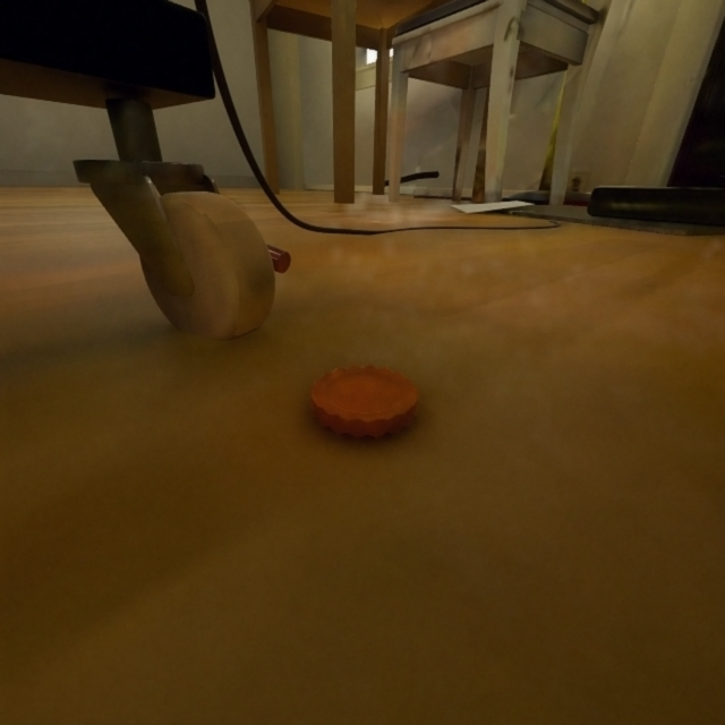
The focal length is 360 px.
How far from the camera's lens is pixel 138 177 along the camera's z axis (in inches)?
5.30

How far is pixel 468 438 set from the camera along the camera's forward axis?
9.9 centimetres

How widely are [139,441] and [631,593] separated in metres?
0.111

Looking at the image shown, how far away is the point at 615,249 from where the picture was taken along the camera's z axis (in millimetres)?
402

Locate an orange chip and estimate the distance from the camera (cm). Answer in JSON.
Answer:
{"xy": [355, 390], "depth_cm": 11.0}

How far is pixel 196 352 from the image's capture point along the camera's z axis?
14.4 cm

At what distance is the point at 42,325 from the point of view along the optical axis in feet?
0.550

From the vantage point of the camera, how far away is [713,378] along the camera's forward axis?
5.22 inches

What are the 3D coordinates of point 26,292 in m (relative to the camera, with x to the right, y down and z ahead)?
(-0.198, -0.041, 0.214)

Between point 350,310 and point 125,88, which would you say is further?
point 350,310

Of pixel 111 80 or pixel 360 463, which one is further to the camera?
pixel 111 80

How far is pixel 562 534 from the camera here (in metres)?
0.072

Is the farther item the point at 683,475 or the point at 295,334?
the point at 295,334

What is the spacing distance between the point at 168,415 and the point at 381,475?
0.065 m

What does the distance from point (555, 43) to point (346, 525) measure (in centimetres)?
127.9

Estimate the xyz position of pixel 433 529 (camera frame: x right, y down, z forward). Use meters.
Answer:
(0.014, 0.033, 0.073)

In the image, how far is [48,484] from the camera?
0.082 m

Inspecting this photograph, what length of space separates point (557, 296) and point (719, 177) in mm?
872
